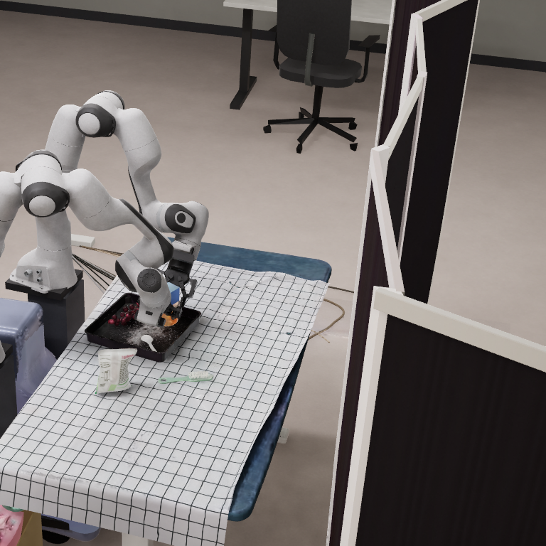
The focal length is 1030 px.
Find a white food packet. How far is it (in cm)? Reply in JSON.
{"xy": [110, 378], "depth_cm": 292.0}
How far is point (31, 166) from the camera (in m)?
2.75
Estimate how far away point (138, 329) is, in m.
3.28
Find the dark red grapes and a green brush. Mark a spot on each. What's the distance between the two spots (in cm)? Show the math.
Dark red grapes: at (126, 320), depth: about 327.0 cm
Green brush: at (190, 378), depth: about 305.8 cm
Offset across the image: about 27.5 cm
Depth offset = 327.0 - 305.8 = 21.2 cm
Distance = sqrt(offset across the image^2 + depth offset^2) = sqrt(27.5^2 + 21.2^2) = 34.7 cm
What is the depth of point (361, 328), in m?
1.94
